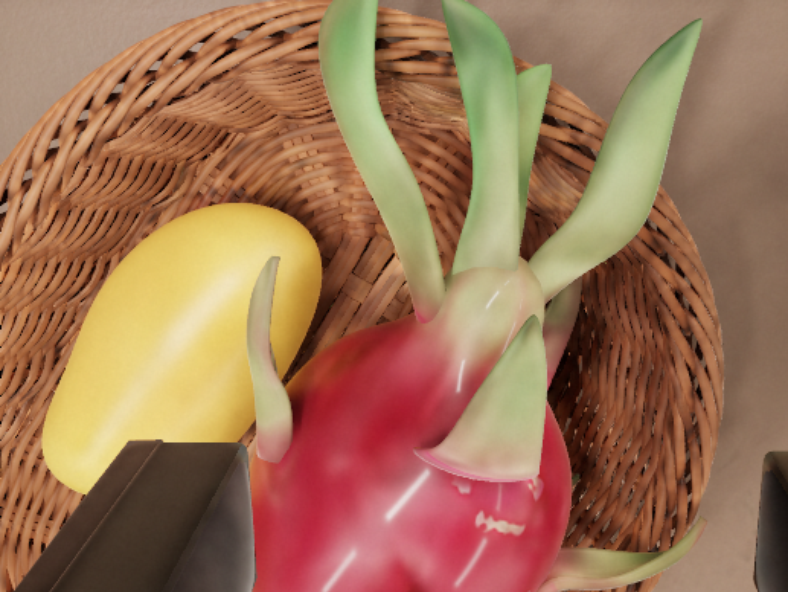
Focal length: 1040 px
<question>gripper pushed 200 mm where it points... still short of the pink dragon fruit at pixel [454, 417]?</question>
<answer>No</answer>
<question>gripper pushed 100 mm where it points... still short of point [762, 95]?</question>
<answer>Yes</answer>
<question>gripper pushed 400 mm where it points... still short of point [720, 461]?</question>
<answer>No</answer>
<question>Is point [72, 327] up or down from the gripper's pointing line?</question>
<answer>In gripper coordinates, pointing straight at point [72, 327] requires the gripper to move down.</answer>
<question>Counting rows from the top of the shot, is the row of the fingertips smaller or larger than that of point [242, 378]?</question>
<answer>The row number is larger for the fingertips.</answer>
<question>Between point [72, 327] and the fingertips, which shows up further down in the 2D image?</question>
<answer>In the 2D image, the fingertips appear further down.</answer>
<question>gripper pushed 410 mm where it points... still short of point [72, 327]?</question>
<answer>No</answer>
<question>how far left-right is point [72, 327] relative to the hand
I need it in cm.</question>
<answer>Estimate: 15.1 cm left.</answer>
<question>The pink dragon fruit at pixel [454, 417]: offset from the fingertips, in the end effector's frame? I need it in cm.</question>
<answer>Move the gripper 1.1 cm left, 4.5 cm down and 12.8 cm forward.</answer>
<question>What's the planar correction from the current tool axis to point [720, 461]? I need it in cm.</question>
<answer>To line the gripper up with point [720, 461] in its own frame, it should move 8.8 cm right and 10.8 cm down.</answer>
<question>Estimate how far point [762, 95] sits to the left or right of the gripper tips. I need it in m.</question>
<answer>Around 0.093 m right.</answer>
